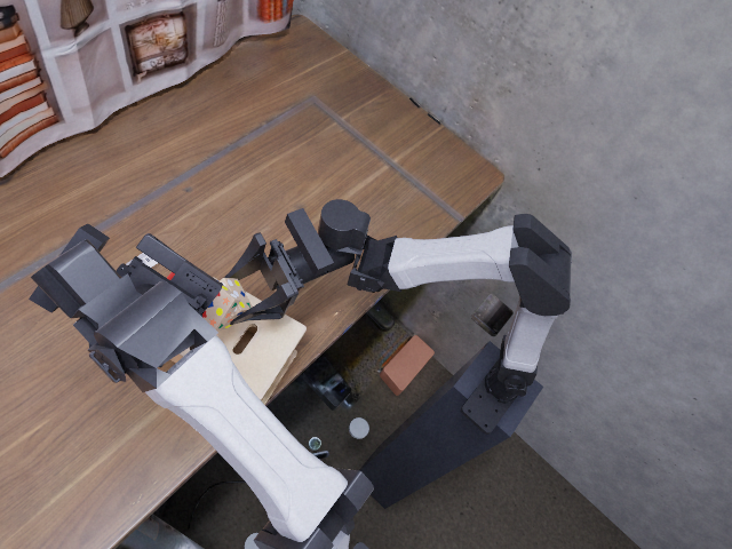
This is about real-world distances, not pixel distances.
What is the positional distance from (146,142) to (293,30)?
1.850 ft

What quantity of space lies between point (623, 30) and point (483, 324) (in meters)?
0.64

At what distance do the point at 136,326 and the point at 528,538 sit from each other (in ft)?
5.82

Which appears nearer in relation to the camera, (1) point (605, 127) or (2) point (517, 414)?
(2) point (517, 414)

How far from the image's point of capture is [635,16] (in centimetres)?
102.4

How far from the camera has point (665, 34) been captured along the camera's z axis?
1.01 metres

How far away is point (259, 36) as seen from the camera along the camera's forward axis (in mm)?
1452

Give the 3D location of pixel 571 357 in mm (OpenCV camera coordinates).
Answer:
(601, 243, 1616)

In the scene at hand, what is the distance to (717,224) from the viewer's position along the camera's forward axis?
1.14 meters

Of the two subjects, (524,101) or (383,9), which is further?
(383,9)

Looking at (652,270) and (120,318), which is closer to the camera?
(120,318)

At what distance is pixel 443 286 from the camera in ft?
5.96

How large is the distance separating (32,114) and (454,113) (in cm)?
93.6

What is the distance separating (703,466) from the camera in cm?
151.5

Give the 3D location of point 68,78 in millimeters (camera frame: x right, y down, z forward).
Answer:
(-555, -365, 1028)

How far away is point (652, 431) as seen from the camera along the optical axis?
156.9 centimetres

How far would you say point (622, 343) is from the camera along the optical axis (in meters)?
1.46
